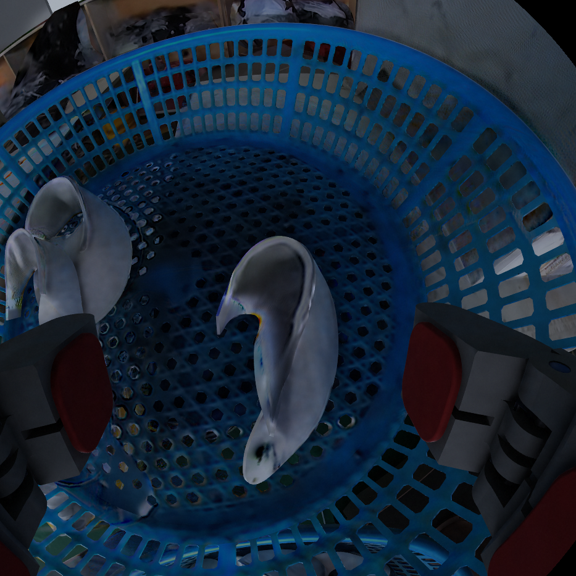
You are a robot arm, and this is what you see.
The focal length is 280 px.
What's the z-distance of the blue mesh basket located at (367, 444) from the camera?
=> Approximately 159 mm.
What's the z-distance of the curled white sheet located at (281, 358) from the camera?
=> Approximately 129 mm.
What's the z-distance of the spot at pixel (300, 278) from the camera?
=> Approximately 149 mm.
